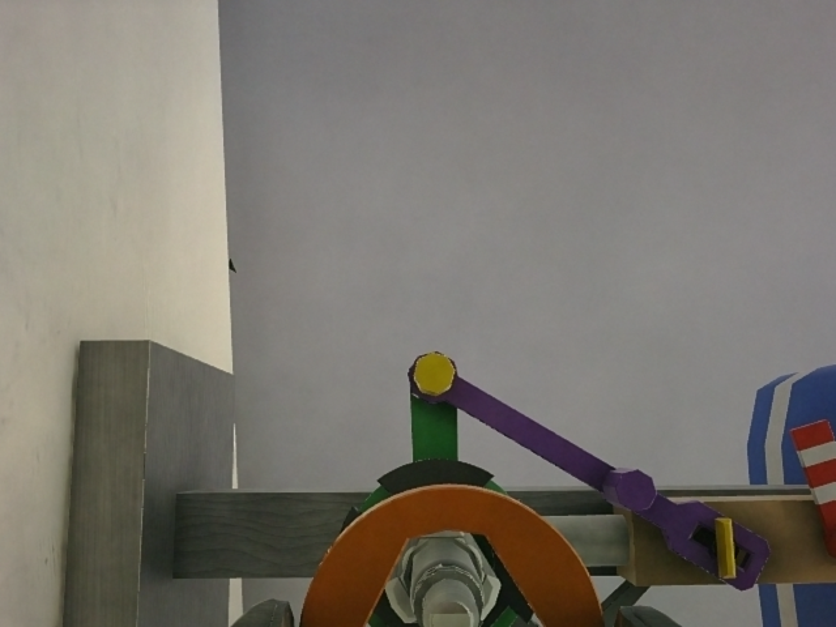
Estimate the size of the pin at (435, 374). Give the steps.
Actual size ≈ 1.3 cm
Opposite edges: (415, 369), (451, 378)
Size in pixels = √((451 − 415)² + (378 − 369)²) = 37 px
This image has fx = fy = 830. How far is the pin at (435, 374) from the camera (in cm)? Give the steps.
Distance from the camera = focal length × actual size / size in pixels = 830 × 1.3 / 37 = 29.2 cm
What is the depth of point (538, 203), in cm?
58.4
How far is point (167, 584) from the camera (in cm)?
33.0
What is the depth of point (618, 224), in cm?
58.6
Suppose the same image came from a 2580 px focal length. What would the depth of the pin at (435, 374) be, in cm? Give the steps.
Distance from the camera = focal length × actual size / size in pixels = 2580 × 1.3 / 37 = 90.6 cm
